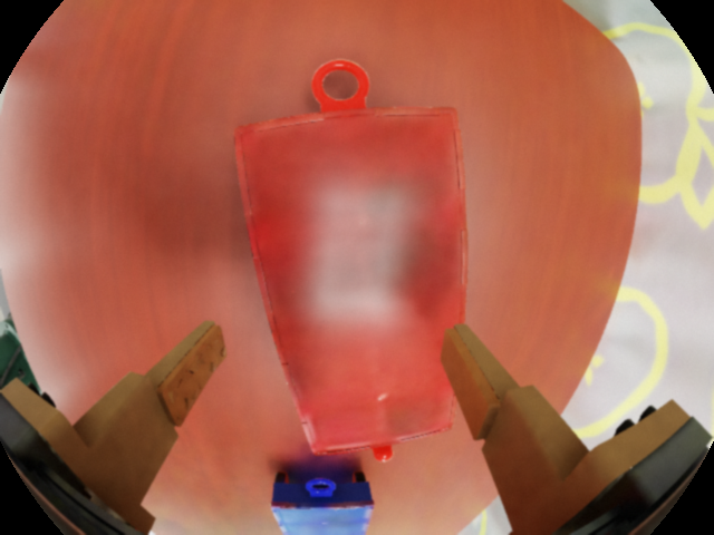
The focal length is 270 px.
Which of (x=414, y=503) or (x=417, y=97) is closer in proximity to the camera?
(x=417, y=97)

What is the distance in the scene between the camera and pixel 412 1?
0.10 meters

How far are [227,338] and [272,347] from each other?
0.089ft

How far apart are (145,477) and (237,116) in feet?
0.46

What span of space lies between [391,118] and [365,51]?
66 mm

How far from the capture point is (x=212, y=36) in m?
0.09

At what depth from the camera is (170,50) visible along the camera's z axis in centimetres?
8.9

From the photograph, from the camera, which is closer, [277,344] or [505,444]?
[505,444]

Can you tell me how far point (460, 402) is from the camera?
0.203ft

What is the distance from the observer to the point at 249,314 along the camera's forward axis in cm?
13.7

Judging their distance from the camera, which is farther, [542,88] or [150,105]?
[542,88]

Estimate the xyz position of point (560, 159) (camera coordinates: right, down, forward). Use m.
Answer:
(0.131, -0.069, 0.133)

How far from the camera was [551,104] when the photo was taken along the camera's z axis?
121mm

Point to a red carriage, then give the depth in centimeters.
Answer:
(362, 232), 8.7 centimeters

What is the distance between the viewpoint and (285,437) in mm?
168

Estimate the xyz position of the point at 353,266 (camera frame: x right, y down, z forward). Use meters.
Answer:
(-0.001, 0.000, 0.090)

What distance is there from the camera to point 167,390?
0.05 meters

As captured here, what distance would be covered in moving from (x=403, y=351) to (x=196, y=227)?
0.11 metres
